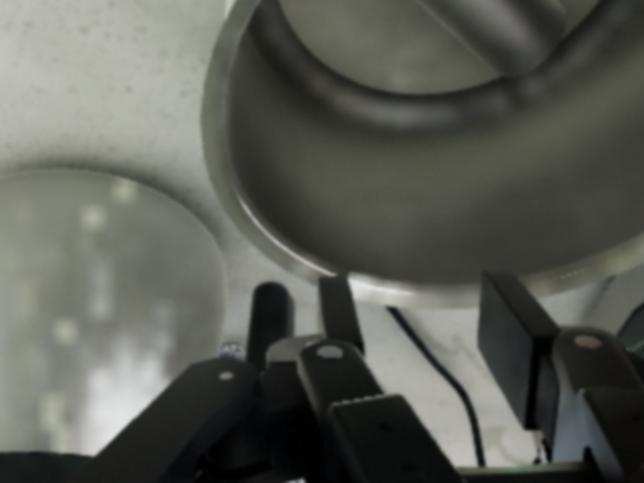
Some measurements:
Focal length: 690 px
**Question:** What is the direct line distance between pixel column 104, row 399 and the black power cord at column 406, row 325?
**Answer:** About 9.1 inches.

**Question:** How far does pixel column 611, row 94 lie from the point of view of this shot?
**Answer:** About 10.8 inches.

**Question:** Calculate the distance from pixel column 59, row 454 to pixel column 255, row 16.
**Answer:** About 7.1 inches.

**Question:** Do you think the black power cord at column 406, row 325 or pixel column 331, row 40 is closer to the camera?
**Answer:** Pixel column 331, row 40.

